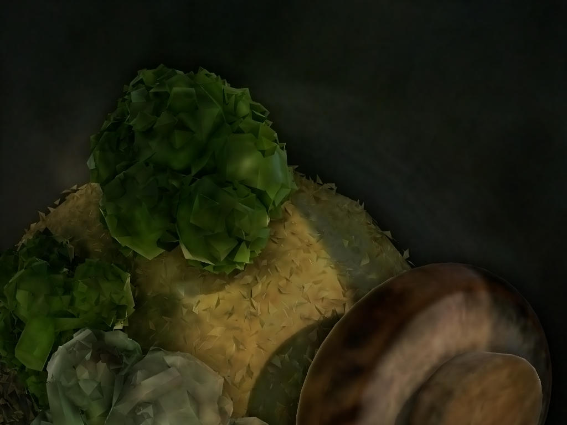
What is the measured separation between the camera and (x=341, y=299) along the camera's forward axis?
0.224 ft

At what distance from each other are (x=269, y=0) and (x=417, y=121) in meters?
0.063

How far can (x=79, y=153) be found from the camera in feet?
0.278

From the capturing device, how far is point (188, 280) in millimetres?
67

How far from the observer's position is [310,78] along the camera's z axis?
0.090 m

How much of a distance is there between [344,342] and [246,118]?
52 millimetres

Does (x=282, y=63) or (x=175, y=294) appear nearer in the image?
(x=175, y=294)

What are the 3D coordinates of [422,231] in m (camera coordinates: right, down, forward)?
(0.046, 0.006, 0.082)

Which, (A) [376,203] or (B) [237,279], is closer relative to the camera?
(B) [237,279]

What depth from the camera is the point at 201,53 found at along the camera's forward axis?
0.283ft

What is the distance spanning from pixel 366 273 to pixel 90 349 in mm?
68

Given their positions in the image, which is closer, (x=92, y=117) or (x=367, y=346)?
(x=367, y=346)

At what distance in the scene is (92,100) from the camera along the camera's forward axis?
81mm

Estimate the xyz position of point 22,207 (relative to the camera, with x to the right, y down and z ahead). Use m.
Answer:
(-0.098, -0.002, 0.070)

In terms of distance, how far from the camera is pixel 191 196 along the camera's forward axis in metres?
0.052

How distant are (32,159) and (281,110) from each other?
0.101m

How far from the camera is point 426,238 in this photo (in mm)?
80

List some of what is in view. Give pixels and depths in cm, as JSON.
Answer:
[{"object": "large broccoli floret", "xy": [170, 149], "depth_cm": 5.6}]
